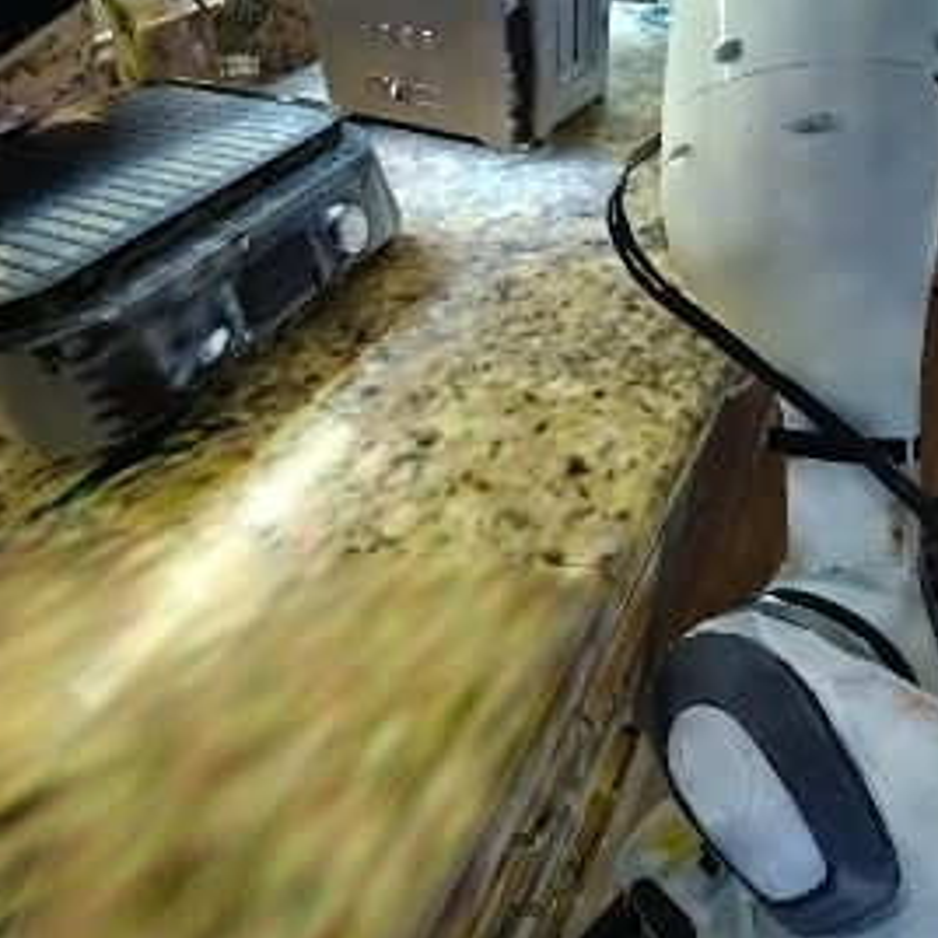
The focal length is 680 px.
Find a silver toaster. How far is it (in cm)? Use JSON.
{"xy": [463, 1], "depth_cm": 54.0}
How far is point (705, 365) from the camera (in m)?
0.39
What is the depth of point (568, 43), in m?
0.60
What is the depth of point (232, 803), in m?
0.24
